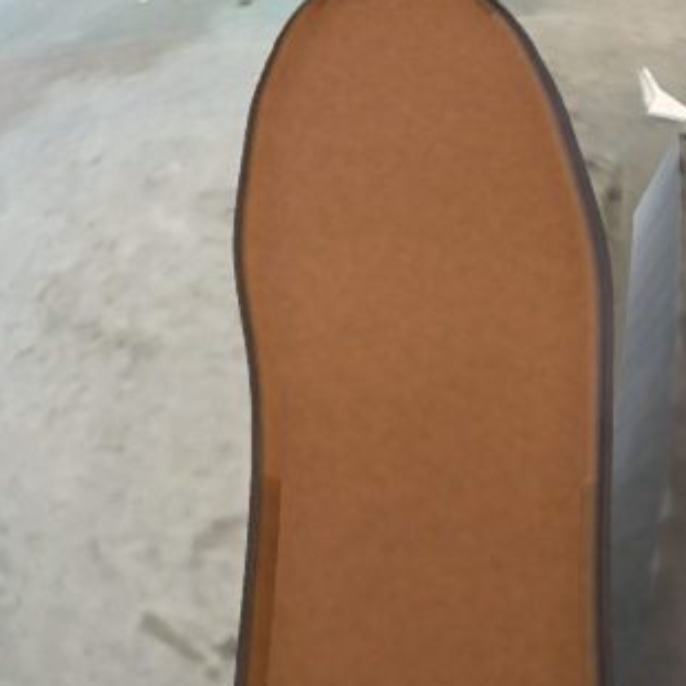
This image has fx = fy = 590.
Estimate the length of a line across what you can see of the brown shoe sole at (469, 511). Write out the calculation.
Physical size ≈ 5.8 cm
Edge pixels: (249, 511), (611, 511)
Size in pixels = 611 − 249 = 362 px
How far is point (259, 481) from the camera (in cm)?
9.2
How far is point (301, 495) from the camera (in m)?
0.096
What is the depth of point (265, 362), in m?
0.104
